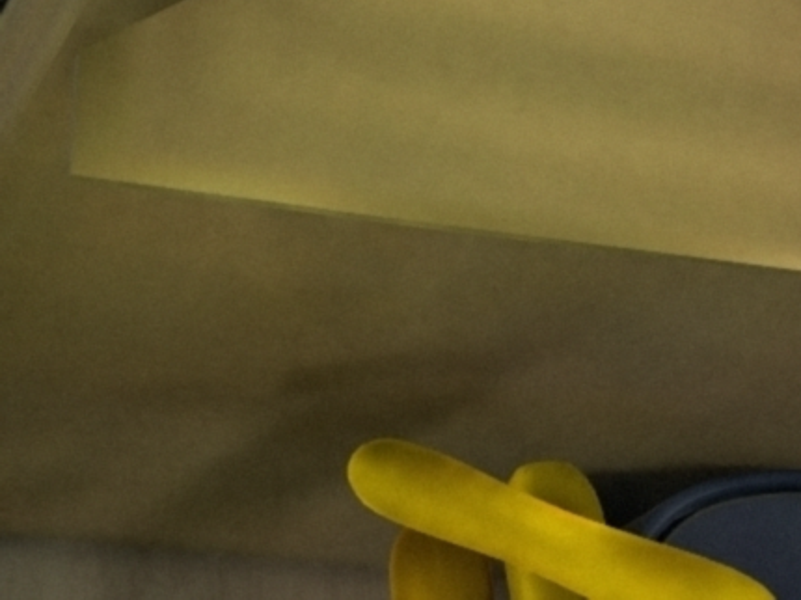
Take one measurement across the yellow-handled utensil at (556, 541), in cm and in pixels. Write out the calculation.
Actual span ≈ 1.7 cm
Edge pixels: (543, 577), (568, 512)
Apparent span = √((568 - 543)² + (577 - 512)²) = 70 px
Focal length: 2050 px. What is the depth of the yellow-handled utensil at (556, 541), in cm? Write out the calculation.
Depth = focal length × actual span / apparent span = 2050 × 1.7 / 70 = 49.8 cm
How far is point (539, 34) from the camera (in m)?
0.42
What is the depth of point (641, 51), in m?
0.43
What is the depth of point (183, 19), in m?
0.38
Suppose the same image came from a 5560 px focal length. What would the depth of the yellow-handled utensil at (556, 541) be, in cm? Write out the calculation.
Depth = focal length × actual span / apparent span = 5560 × 1.7 / 70 = 135.0 cm
